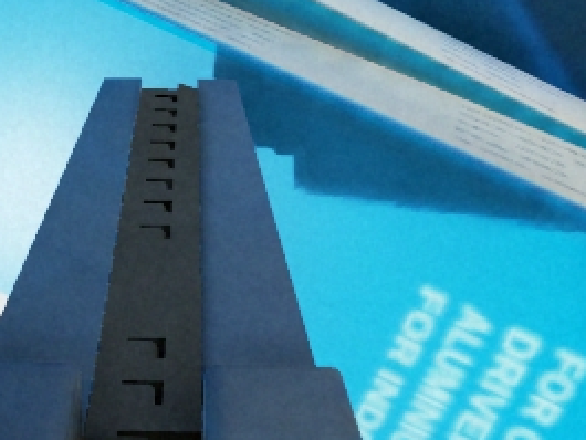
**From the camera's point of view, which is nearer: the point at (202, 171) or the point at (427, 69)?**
point at (202, 171)

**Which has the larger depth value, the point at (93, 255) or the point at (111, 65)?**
point at (111, 65)

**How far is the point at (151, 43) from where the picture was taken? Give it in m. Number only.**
0.108

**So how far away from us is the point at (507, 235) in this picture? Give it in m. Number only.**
0.107

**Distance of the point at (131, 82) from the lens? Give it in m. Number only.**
0.092

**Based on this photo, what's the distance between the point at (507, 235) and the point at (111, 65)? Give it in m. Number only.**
0.046

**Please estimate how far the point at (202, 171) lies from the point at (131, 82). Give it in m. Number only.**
0.023

